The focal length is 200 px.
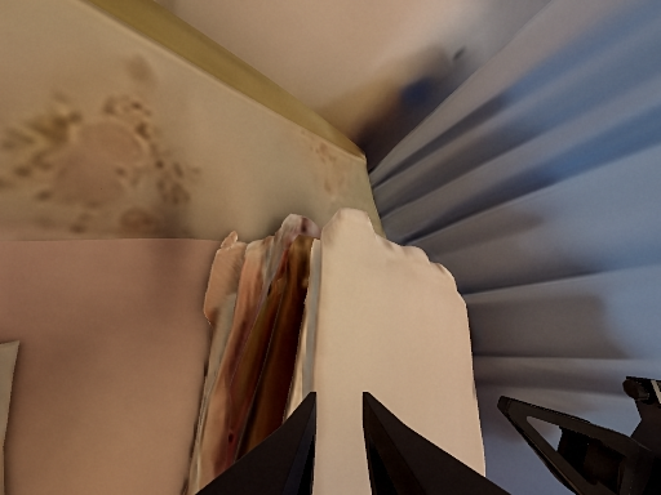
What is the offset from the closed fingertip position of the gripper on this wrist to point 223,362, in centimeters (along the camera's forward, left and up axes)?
(10.0, 10.5, -3.9)

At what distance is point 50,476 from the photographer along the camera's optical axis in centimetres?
13.2

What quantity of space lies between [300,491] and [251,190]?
12.25 inches

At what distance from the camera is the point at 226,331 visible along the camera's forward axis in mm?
206

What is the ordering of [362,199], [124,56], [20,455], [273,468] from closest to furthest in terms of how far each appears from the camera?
[273,468], [20,455], [124,56], [362,199]

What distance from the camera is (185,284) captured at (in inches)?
8.34

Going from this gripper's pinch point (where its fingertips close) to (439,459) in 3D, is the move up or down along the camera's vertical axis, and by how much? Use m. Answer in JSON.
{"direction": "up", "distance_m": 0.025}

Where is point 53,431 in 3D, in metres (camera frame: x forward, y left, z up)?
(0.138, 0.193, -0.128)

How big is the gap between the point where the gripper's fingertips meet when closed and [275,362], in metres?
0.090

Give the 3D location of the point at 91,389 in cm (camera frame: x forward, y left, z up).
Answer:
(15.3, 18.5, -11.0)

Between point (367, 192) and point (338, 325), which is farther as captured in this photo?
point (367, 192)

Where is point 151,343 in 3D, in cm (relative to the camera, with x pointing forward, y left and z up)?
(18.2, 16.4, -8.8)

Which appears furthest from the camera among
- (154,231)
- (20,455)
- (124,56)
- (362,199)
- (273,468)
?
(362,199)

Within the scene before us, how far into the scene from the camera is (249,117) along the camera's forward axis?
1.133 feet

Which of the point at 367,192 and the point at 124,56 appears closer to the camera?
the point at 124,56

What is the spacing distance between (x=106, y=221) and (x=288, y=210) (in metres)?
0.209

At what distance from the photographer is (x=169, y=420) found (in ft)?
0.573

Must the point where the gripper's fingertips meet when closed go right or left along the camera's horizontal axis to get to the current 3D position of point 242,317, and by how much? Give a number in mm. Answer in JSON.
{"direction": "left", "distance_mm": 96}

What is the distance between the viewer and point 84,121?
200mm

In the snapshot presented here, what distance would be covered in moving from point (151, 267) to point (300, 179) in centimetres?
26.5

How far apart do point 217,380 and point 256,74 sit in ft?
1.688

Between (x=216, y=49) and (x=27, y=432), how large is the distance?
0.514 metres

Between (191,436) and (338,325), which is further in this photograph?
(191,436)

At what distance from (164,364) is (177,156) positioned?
0.234 meters

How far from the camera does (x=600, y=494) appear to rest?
16.3 centimetres

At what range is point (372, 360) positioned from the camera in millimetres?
154

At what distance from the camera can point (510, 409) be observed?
21.1cm
